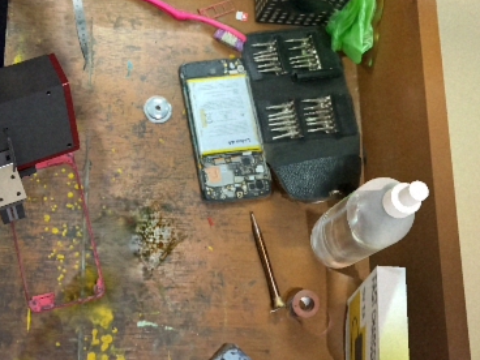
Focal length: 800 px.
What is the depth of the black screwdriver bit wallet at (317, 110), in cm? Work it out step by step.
Actual span ~ 10.7 cm
Edge pixels: (258, 125), (350, 103)
Apparent span = sqrt((350 - 258)**2 + (125 - 103)**2) = 95 px
Depth = focal length * actual span / apparent span = 800 * 10.7 / 95 = 90.1 cm
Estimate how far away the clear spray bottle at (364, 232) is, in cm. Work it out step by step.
Actual span ~ 5.5 cm
Edge pixels: (346, 197), (374, 252)
Apparent span = sqrt((374 - 346)**2 + (252 - 197)**2) = 62 px
Depth = focal length * actual span / apparent span = 800 * 5.5 / 62 = 71.0 cm
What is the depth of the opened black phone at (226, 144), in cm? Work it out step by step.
Actual span ~ 15.8 cm
Edge pixels: (211, 58), (237, 200)
Apparent span = sqrt((237 - 211)**2 + (200 - 58)**2) = 144 px
Depth = focal length * actual span / apparent span = 800 * 15.8 / 144 = 87.8 cm
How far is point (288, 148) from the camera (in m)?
0.843
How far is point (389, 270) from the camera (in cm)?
67.7
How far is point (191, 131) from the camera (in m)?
0.836
